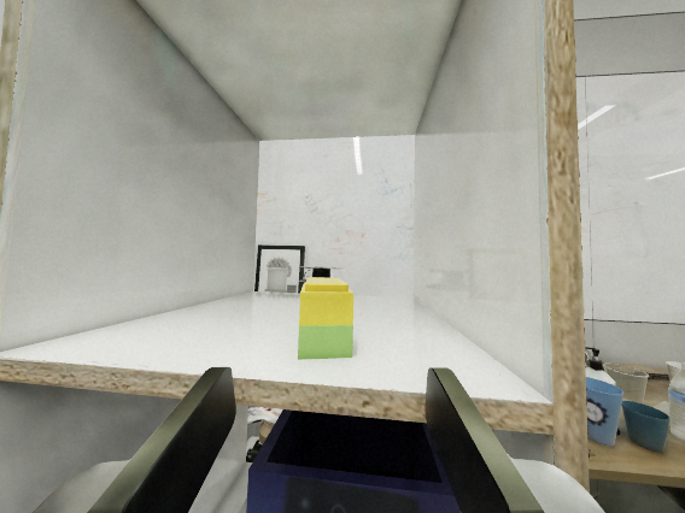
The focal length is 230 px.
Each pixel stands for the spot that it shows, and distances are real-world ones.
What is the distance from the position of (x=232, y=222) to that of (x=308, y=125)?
203 mm

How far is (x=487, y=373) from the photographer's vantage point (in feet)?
0.391

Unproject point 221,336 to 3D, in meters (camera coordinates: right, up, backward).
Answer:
(-0.089, -0.058, -0.169)

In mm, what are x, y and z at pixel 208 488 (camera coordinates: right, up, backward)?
(-181, -312, -316)

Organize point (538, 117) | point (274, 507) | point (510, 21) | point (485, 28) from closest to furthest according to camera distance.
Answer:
point (538, 117), point (510, 21), point (485, 28), point (274, 507)

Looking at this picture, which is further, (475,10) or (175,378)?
(475,10)

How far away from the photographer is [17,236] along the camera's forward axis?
0.137 m

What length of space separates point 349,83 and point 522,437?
36.3 cm

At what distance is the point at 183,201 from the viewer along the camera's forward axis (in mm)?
257

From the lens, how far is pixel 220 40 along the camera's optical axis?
0.760ft

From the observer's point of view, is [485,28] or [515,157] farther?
[485,28]

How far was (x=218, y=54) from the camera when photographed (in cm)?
24.9

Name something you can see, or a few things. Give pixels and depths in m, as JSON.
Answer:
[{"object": "toy block", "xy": [327, 302], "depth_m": 0.135}, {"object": "teal cup", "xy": [654, 424], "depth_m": 0.552}, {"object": "green yellow block", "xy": [308, 343], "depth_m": 0.133}]

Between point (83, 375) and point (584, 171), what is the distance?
1.718 m

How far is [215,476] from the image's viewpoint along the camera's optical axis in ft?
1.085

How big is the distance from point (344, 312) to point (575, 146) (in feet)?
0.440

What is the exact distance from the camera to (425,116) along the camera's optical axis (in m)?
0.319

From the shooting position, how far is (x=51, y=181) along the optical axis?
0.150 m
